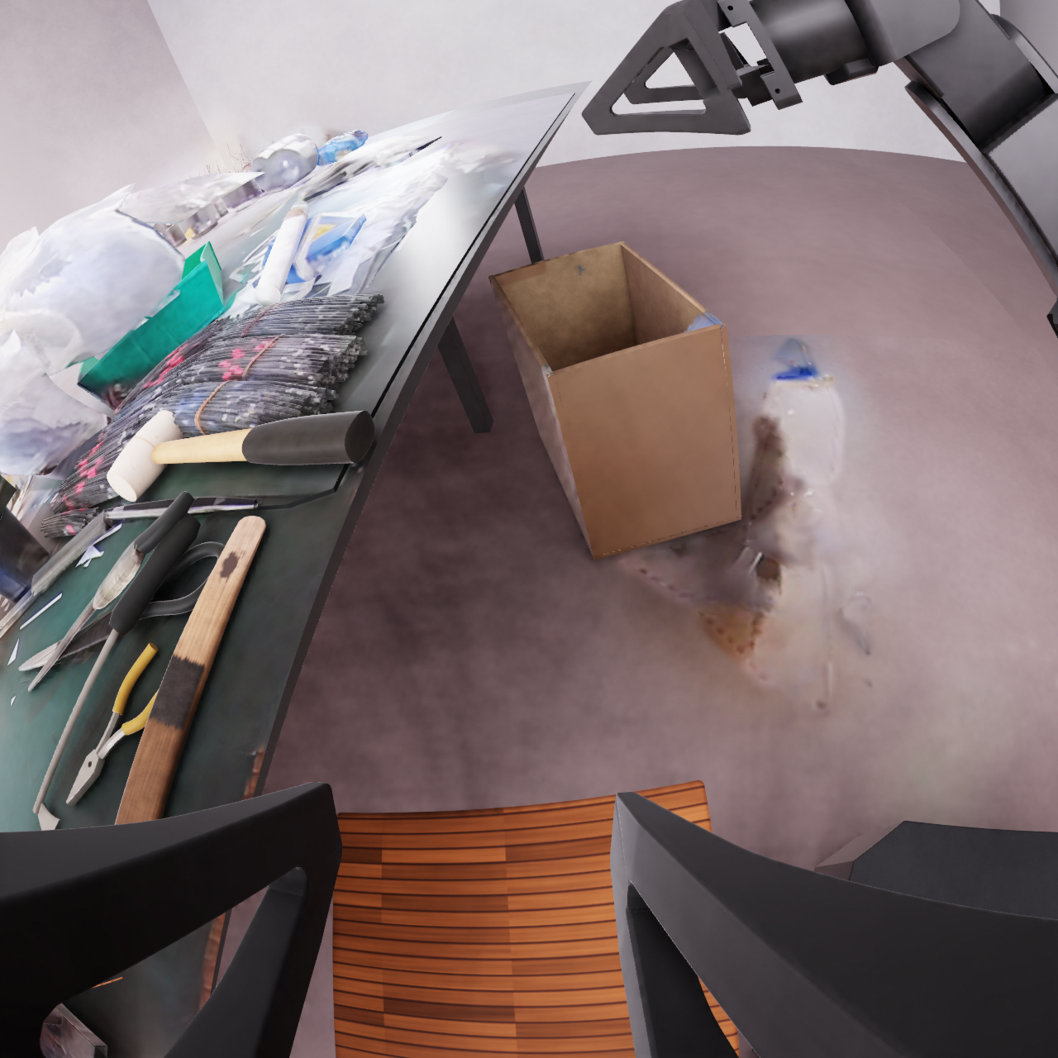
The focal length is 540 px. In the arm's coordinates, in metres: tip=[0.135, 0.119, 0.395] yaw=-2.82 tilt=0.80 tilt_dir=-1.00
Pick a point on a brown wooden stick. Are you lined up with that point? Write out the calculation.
Brown wooden stick: at (154, 742)
Where the gripper would land, going straight down: (637, 874)
Offset right in the image: about -0.234 m
Offset up in the image: about 0.040 m
Image right, in the arm's axes = (cos(yaw), sin(yaw)) = (cos(-2.82), sin(-2.82)) = (-0.949, -0.316)
Image up, in the arm's axes = (-sin(yaw), cos(yaw)) = (0.316, -0.949)
Move = offset right * image right + offset up * image up = -0.234 * (-0.949, -0.316) + 0.040 * (0.316, -0.949) = (0.235, 0.036) m
New position = tip + move = (0.135, 0.119) + (0.235, 0.036) = (0.370, 0.155) m
Distance to move = sqrt(0.235^2 + 0.036^2) = 0.238 m
Lined up (within 0.02 m)? 0.238 >= 0.02, so no
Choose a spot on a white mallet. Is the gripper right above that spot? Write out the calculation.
White mallet: at (332, 430)
Where the gripper would land, going straight down: (637, 874)
Offset right in the image: about -0.147 m
Offset up in the image: about 0.242 m
Image right, in the arm's axes = (cos(yaw), sin(yaw)) = (cos(-2.82), sin(-2.82)) = (-0.949, -0.316)
Image up, in the arm's axes = (-sin(yaw), cos(yaw)) = (0.316, -0.949)
Move = offset right * image right + offset up * image up = -0.147 * (-0.949, -0.316) + 0.242 * (0.316, -0.949) = (0.216, -0.183) m
New position = tip + move = (0.135, 0.119) + (0.216, -0.183) = (0.351, -0.064) m
Distance to move = sqrt(0.216^2 + (-0.183)^2) = 0.283 m
Lined up (within 0.02 m)? 0.283 >= 0.02, so no
